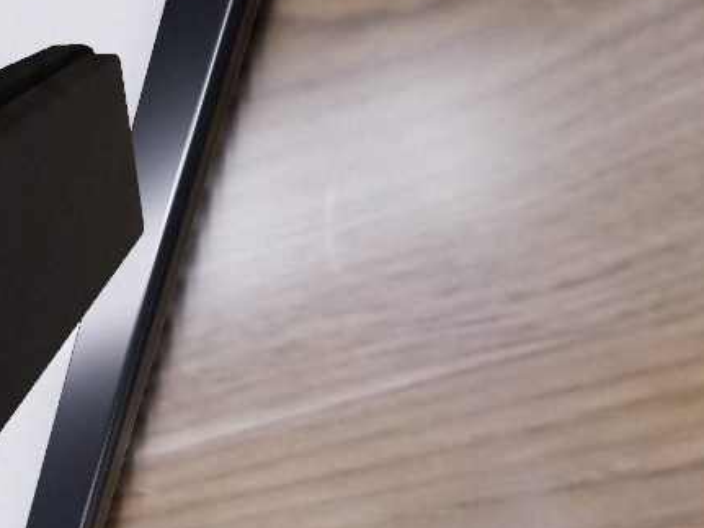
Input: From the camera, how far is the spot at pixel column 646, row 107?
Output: Maybe 161 mm.
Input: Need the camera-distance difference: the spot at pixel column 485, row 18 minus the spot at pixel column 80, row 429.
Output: That's about -39 mm.
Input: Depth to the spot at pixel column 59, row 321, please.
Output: Looks like 77 mm.
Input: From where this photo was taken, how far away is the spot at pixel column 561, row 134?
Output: 166 mm.
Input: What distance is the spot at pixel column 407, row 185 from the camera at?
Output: The depth is 177 mm.
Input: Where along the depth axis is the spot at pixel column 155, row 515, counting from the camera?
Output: Roughly 220 mm.
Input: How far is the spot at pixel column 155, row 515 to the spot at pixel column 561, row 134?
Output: About 131 mm, straight-line.
